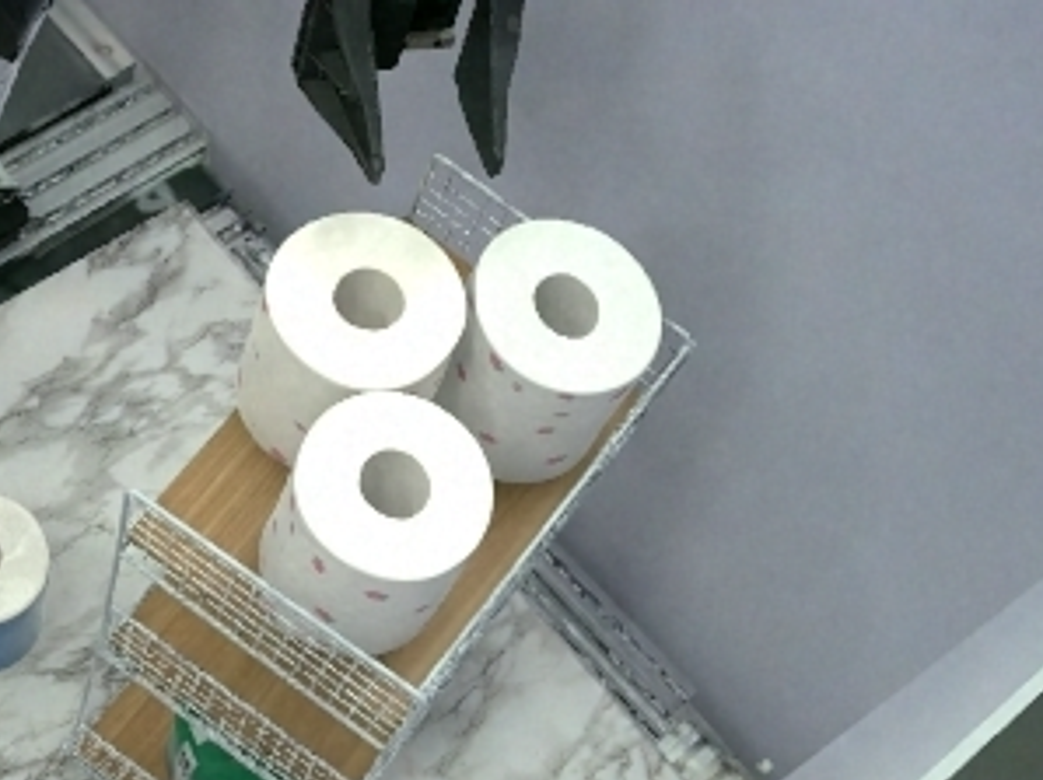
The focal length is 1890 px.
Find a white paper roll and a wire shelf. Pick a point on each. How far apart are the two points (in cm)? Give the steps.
White paper roll: pixel (386, 557), depth ≈ 98.3 cm
Wire shelf: pixel (173, 620), depth ≈ 124.1 cm
Gap in the image plane ≈ 14.2 cm
Depth gap = 124.1 - 98.3 = 25.8 cm
Total distance = √(gap in the image plane² + depth gap²) = √(14.2² + 25.8²) = 29.4 cm
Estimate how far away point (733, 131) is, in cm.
121.2
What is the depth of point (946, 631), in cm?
133.0
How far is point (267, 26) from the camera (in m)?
1.529
